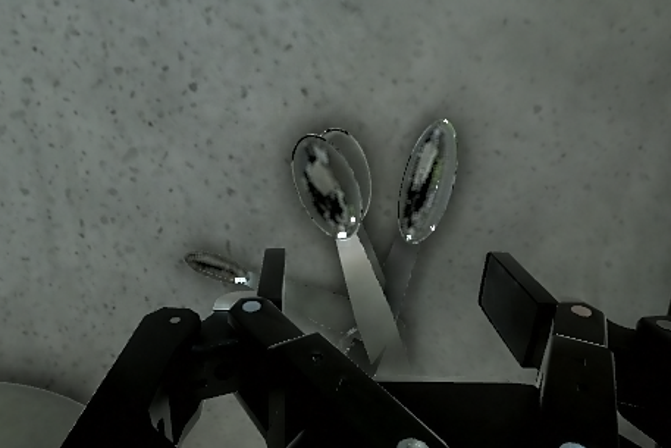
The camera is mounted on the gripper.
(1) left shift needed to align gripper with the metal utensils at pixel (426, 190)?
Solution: no
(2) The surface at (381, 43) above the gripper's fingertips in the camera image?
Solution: yes
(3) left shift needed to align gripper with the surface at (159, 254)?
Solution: yes
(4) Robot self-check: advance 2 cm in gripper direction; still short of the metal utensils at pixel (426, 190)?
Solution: yes
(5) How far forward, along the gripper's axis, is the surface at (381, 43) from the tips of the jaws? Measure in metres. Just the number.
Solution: 0.039
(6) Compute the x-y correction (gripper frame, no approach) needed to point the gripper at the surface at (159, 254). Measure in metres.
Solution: left: 0.093 and down: 0.013
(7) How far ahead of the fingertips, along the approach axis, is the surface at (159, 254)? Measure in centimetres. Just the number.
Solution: 3.9
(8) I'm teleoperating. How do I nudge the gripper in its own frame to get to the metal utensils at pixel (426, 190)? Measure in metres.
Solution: right: 0.024, up: 0.018 and forward: 0.034
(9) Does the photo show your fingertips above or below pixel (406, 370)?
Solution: above
